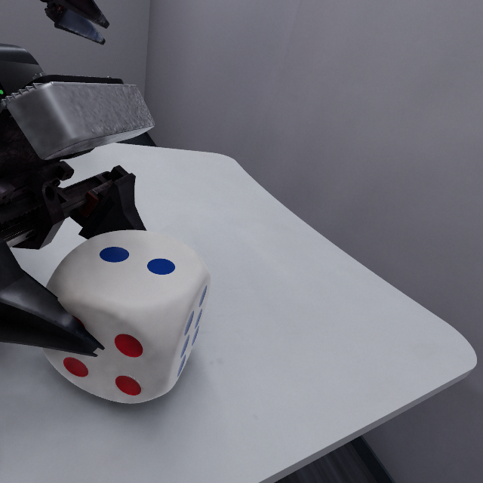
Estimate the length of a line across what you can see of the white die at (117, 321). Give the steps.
Actual size ≈ 10.6 cm
Endpoints: (93, 394), (148, 231)
Size in pixels = √((148 - 93)² + (394 - 231)²) = 172 px
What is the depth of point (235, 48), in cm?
147.0
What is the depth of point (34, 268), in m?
0.29
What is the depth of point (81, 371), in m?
0.18
